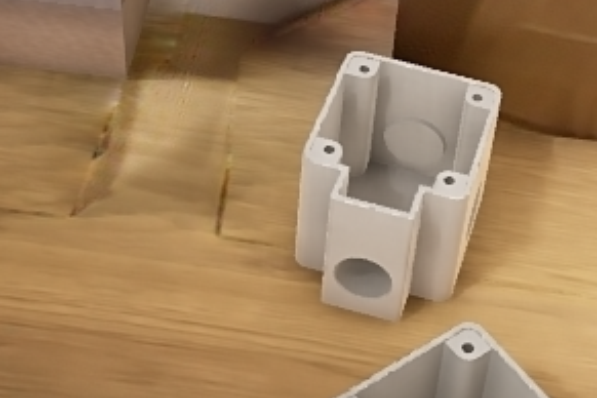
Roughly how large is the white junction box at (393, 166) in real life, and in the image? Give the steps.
True size ≈ 8.6 cm
Opposite edges: (358, 311), (419, 66)
Apparent size = sqrt((419 - 358)^2 + (311 - 66)^2) = 252 px
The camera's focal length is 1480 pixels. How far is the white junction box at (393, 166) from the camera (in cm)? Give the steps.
Distance from the camera = focal length * true size / apparent size = 1480 * 8.6 / 252 = 50.5 cm
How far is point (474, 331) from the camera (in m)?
0.434
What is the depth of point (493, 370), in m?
0.433
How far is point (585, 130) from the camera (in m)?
0.571
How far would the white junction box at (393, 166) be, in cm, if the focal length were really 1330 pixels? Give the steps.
Distance from the camera = focal length * true size / apparent size = 1330 * 8.6 / 252 = 45.4 cm
